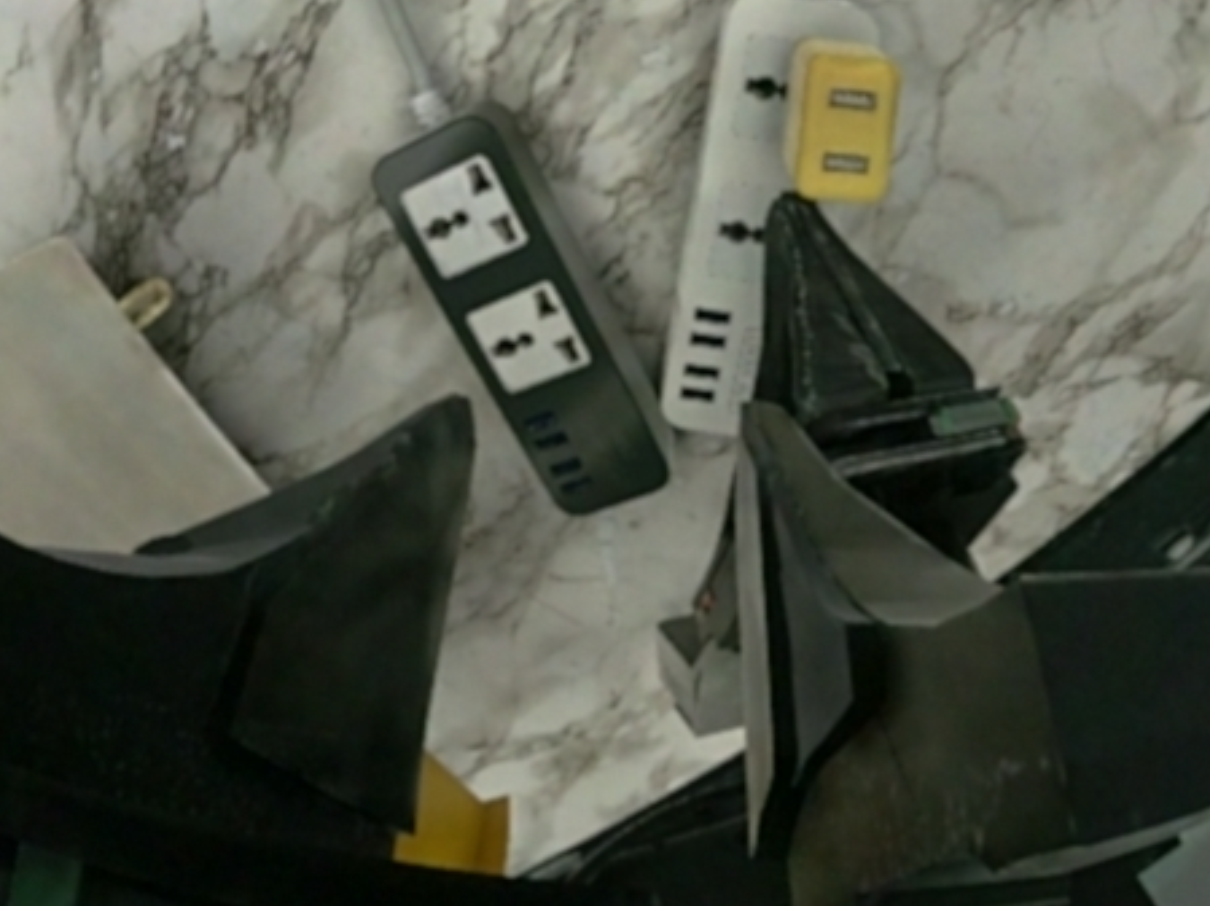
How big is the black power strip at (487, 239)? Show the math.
True size: about 17.0 cm
Edge pixels: (415, 97), (622, 504)
Apparent size = sqrt((622 - 415)^2 + (504 - 97)^2) = 457 px
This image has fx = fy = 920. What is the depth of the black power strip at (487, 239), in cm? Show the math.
Depth = focal length * true size / apparent size = 920 * 17.0 / 457 = 34.2 cm
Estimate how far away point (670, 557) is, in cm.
40.4
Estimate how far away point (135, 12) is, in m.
0.304
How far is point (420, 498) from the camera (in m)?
0.122
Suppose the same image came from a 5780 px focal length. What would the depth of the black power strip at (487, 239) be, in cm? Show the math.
Depth = focal length * true size / apparent size = 5780 * 17.0 / 457 = 215.0 cm
